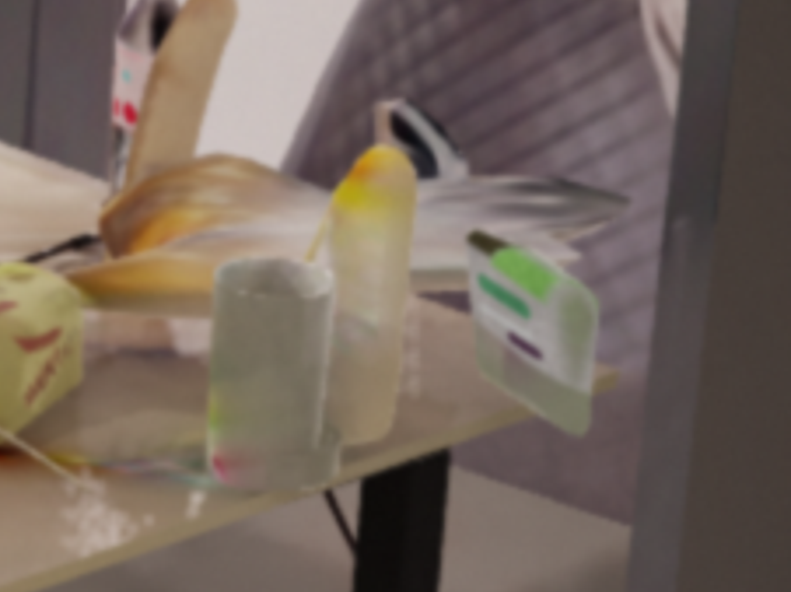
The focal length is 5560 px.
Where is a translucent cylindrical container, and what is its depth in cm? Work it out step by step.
Position in the image: (295, 453)
Endpoints: (274, 260), (274, 490)
Span in the image = 490 - 260 = 230 px
Real span: about 16.9 cm
Depth = focal length * real span / span in the image = 5560 * 16.9 / 230 = 408.5 cm
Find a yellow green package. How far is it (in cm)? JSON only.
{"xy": [33, 352], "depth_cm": 412.7}
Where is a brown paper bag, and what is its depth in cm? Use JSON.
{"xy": [173, 110], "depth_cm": 435.0}
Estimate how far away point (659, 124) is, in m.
4.796
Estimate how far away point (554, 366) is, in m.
4.118
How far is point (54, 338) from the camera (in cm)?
414.6
